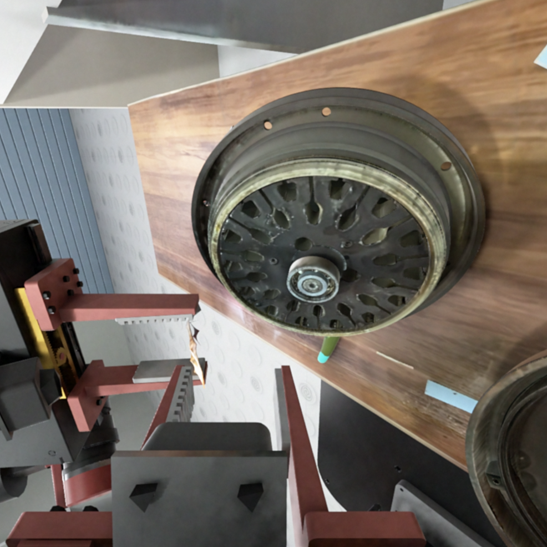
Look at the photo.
Prompt: I want to know how far the long light-blue strip located at (464,400) is from the camera.
Response: The depth is 0.291 m.

Prompt: Is the point at (402,211) further back in the scene than the fan motor located at (307,253)?
Response: No

Prompt: distance camera the point at (504,392)
Response: Roughly 0.227 m.

Prompt: Tell me the distance from the camera to the point at (525,527).
Response: 0.236 m.

Prompt: Farther one, the point at (79,392) or the point at (510,536)?
Response: The point at (510,536), by depth.

Prompt: Check which of the point at (3,303) and the point at (416,344) is farther from the camera.
Response: The point at (416,344) is the more distant one.

Prompt: If you measured straight from the fan motor located at (307,253) to the long light-blue strip located at (464,400) with a ruler, what would you get?
Response: About 0.193 m, straight-line.

